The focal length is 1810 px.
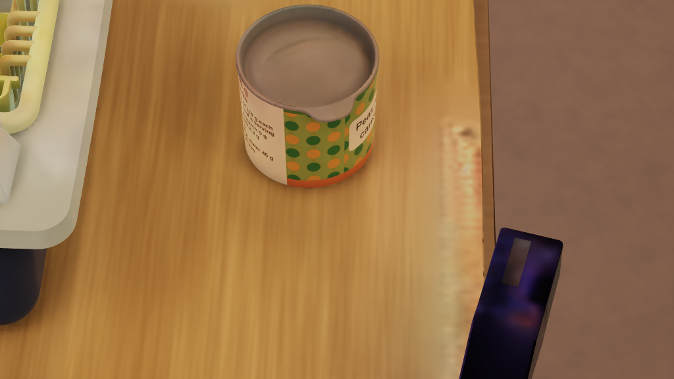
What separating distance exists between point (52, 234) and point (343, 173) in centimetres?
16.4

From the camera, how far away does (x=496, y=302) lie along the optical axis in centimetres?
70.9

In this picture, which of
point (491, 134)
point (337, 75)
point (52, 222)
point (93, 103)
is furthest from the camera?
point (491, 134)

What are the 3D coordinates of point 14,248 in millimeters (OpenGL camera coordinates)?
(-127, -23, -714)

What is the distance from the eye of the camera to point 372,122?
2.703 feet

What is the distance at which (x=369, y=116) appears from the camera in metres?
0.813

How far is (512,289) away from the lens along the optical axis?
0.712m

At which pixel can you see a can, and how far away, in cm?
(291,108), 78.2 cm

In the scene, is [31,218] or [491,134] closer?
[31,218]

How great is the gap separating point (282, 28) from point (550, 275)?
0.613 feet

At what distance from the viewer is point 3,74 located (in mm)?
763

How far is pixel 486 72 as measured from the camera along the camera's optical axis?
2.917 ft

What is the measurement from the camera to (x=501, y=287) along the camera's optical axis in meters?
0.713

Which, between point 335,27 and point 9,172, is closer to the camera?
point 9,172

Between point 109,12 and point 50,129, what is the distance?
0.077 metres

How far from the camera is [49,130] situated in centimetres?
74.0

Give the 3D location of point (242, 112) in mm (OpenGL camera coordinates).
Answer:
(-43, 35, -820)

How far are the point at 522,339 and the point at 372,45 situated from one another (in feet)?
0.566
